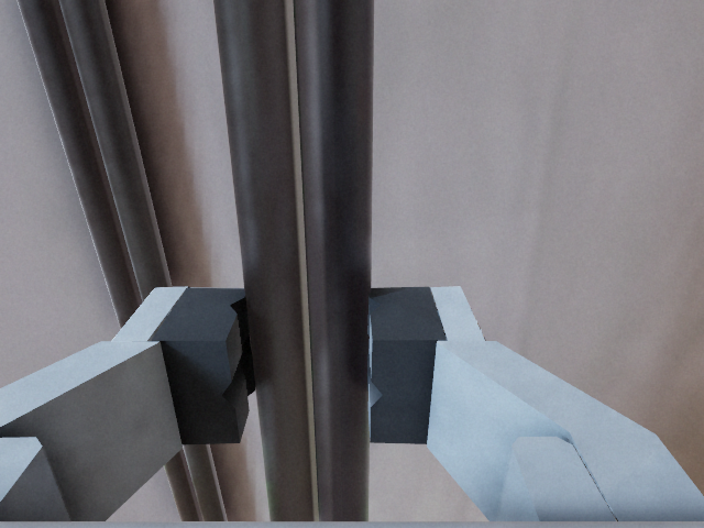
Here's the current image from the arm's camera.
Is the dark grey rod near (274, 314) in excess of 9 cm from the lens? Answer in JSON.
=> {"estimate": false}
distance from camera to point (249, 206), in centimeters? Answer in JSON.
=> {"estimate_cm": 6.1}
Range to point (398, 228), in centimeters? Answer in JSON.
=> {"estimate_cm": 14.7}
In this picture, how far from the camera is point (677, 253), in centimeters? Answer in JSON.
=> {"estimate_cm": 15.4}
Say the depth of point (299, 332). Use centimeters. Answer in JSON.
=> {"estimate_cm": 7.1}
